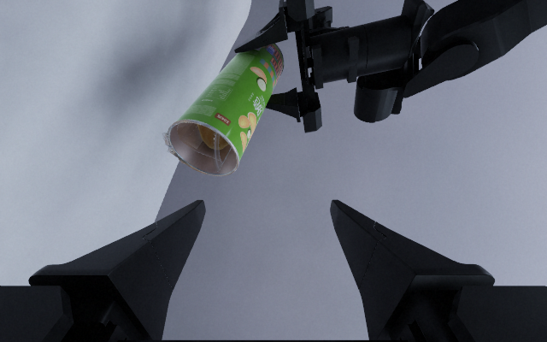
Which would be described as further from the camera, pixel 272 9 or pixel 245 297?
pixel 272 9

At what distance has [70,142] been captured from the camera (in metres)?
0.191

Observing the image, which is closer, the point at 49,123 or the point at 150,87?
the point at 49,123

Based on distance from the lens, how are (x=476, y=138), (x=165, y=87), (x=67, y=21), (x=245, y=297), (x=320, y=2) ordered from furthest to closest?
1. (x=320, y=2)
2. (x=476, y=138)
3. (x=245, y=297)
4. (x=165, y=87)
5. (x=67, y=21)

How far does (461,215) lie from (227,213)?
856 mm

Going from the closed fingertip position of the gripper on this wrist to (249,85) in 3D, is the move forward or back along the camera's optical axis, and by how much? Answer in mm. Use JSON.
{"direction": "forward", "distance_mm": 80}

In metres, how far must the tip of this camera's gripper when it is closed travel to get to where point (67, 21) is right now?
0.202

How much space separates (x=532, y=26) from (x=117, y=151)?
1.451 feet

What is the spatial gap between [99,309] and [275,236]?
677mm

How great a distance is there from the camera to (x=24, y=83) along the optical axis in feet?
0.475

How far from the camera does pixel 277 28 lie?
22.6 cm

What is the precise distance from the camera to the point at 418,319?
0.072 meters

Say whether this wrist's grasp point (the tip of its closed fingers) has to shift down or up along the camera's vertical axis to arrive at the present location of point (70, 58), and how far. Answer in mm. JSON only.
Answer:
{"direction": "up", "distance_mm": 112}

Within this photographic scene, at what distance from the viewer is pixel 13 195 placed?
0.532 ft

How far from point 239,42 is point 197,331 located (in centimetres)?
104.6

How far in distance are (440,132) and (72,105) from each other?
105.4 cm

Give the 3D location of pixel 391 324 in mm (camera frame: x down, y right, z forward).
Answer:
(64, 49, 86)

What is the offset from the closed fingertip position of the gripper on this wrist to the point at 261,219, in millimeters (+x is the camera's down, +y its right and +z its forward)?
(146, -40, 587)

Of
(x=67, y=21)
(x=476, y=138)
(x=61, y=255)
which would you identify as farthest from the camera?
(x=476, y=138)

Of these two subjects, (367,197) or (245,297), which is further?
(367,197)

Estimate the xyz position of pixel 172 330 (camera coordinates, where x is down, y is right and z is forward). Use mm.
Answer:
(504, -320, 659)

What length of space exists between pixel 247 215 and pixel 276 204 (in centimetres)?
10.8

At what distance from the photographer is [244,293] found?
68.8 centimetres

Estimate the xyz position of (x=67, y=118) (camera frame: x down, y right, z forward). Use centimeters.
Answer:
(-4.5, -17.8, 18.0)

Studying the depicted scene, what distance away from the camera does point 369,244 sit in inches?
3.72

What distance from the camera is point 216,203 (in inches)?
28.74

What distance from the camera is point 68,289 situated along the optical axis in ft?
0.238
